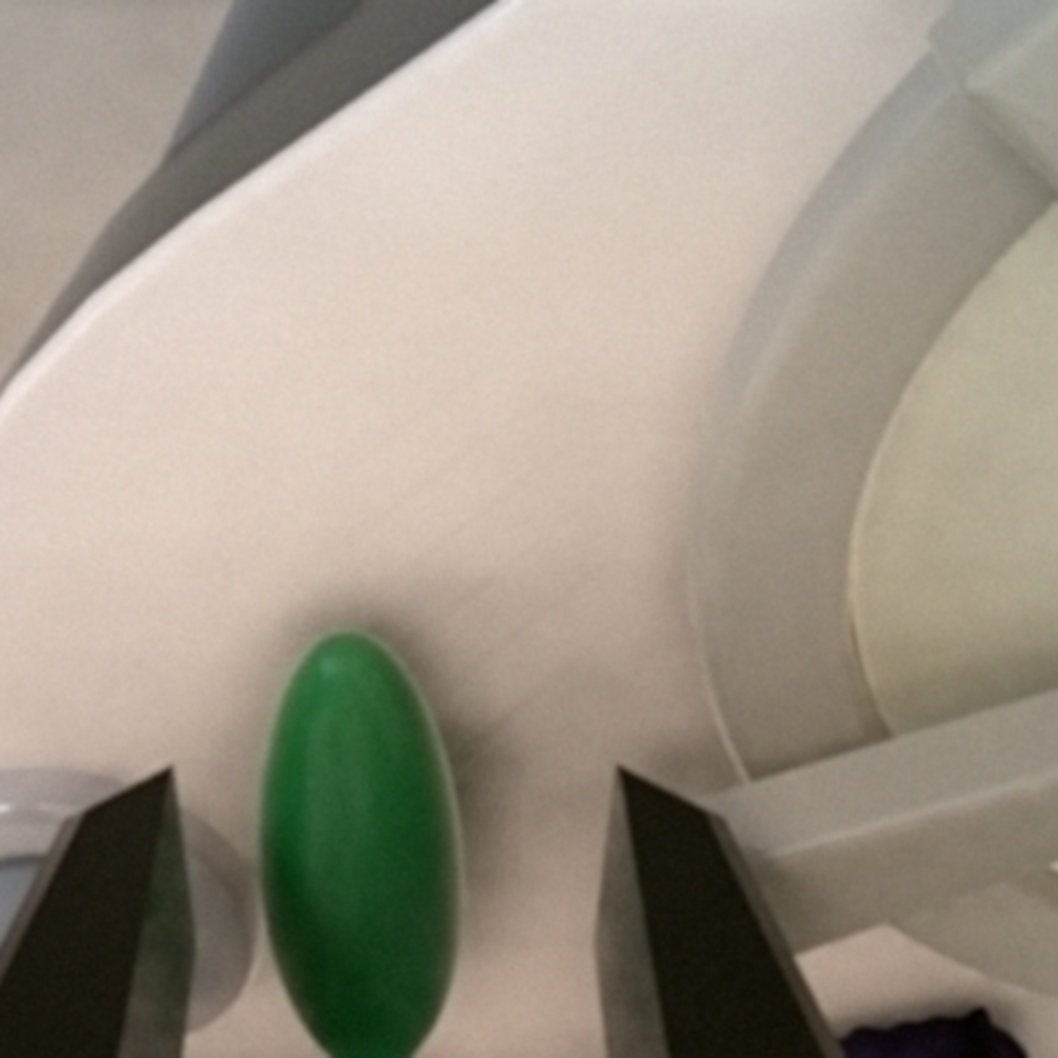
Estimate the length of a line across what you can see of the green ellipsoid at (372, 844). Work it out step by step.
Actual span ≈ 1.9 cm
Edges: (257, 844), (460, 844)
Apparent span = 460 - 257 = 203 px
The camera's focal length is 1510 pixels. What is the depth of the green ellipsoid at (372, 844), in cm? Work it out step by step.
Depth = focal length * actual span / apparent span = 1510 * 1.9 / 203 = 14.1 cm
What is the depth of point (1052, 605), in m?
0.13
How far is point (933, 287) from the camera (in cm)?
11.1
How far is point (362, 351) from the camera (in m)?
0.12
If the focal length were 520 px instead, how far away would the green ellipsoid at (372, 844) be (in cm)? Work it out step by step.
Depth = focal length * actual span / apparent span = 520 * 1.9 / 203 = 4.9 cm
